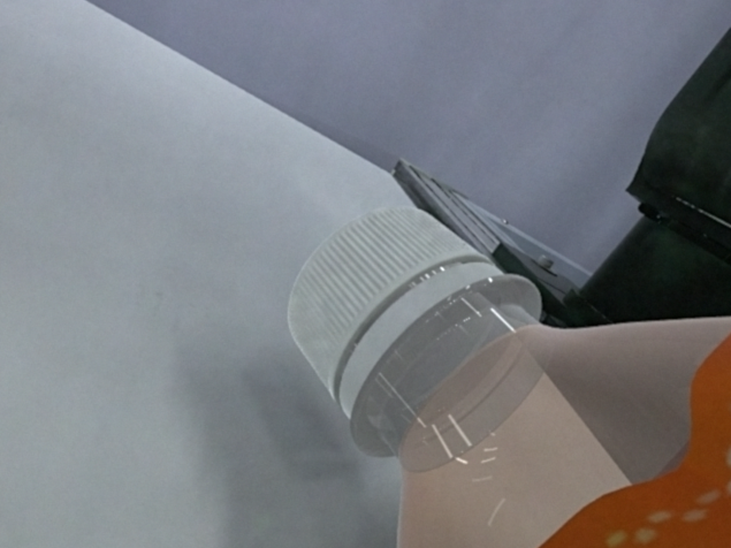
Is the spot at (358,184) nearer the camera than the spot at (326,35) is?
yes
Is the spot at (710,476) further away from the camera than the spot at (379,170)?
no
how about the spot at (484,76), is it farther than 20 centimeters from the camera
yes
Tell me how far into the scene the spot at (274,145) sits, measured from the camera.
Looks like 28.5 centimeters.
